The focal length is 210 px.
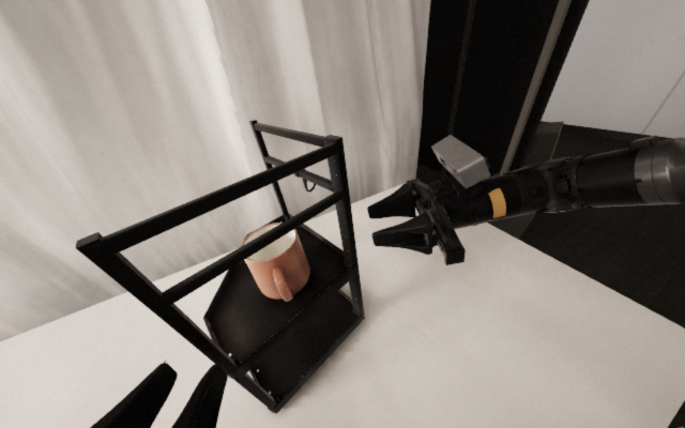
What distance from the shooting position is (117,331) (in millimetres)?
506

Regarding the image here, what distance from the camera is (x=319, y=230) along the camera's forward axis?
2.351ft

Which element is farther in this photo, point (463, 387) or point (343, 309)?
point (343, 309)

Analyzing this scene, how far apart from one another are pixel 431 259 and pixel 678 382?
38.9 centimetres

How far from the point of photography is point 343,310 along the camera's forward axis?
1.526ft

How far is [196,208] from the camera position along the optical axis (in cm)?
16.0

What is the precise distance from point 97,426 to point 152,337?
0.462 meters

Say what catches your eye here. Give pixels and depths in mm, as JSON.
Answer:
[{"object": "black rack", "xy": [274, 327], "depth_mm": 295}]

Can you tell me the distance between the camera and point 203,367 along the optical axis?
420 mm

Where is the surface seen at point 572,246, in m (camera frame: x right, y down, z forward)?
(1.550, 0.220, 1.437)

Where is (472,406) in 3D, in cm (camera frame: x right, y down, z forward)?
(20.2, 29.8, 33.0)

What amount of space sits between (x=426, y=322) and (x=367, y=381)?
16.1 cm

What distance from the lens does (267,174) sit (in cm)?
18.9

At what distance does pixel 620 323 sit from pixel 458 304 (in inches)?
10.72

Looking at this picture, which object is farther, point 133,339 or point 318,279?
point 133,339

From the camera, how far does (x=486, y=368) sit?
1.199ft

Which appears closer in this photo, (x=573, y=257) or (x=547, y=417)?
(x=547, y=417)

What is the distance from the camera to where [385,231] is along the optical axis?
0.883ft
